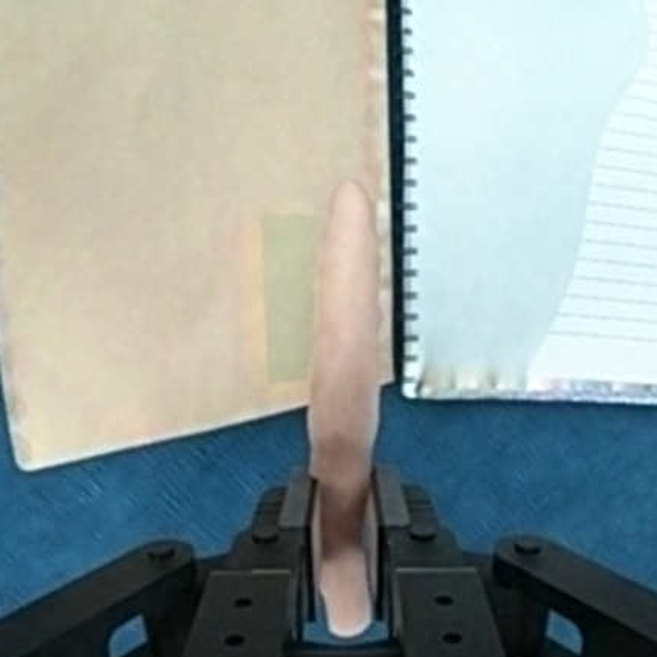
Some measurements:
In the depth comparison of the spiral notebook at column 163, row 74 and the spot at column 629, row 113, the closer one is the spiral notebook at column 163, row 74.
The camera is separated from the spot at column 557, row 158 by 24.0 cm.
The spot at column 442, row 345 is more remote from the camera than the spot at column 246, row 173 by 4.1 cm.
In this photo, of the spot at column 430, row 25 and the spot at column 42, row 181, the one closer to the camera is the spot at column 42, row 181.
From where the picture was taken, the spot at column 155, row 5 is about 18.5 cm away.
